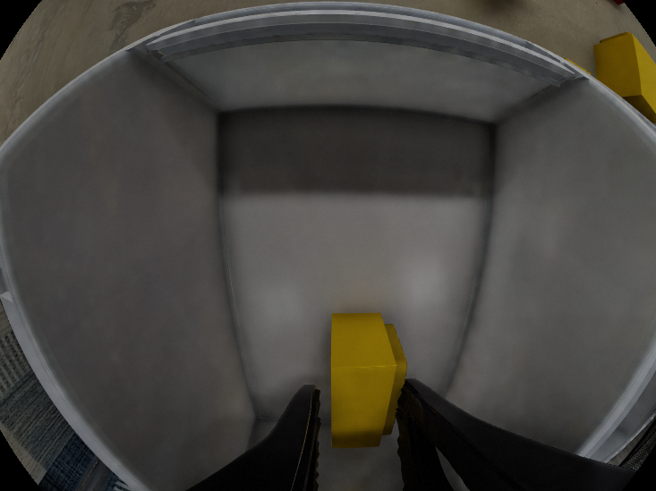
From the camera, how far is the yellow toy brick at (362, 335)? Round it. Write numbers in words. Answer: eight centimetres
What's the depth to pixel (457, 12)? Round it. Write numbers in words. Answer: seven centimetres
For this image, determine the depth of pixel (521, 359). Round it. Write numbers in words. Answer: six centimetres
dist pixel (276, 177) to pixel (457, 12)? Round it. Write numbers in words. Answer: ten centimetres
Along the viewing direction, how far away is pixel (494, 406)? Round it. Write numbers in words. Answer: seven centimetres
Estimate how far from the lens pixel (331, 98) is. Round it. Write numbers in words. Answer: seven centimetres
If I'm looking through this camera, how far away is pixel (276, 177)? Round it. Write numbers in words. Answer: nine centimetres
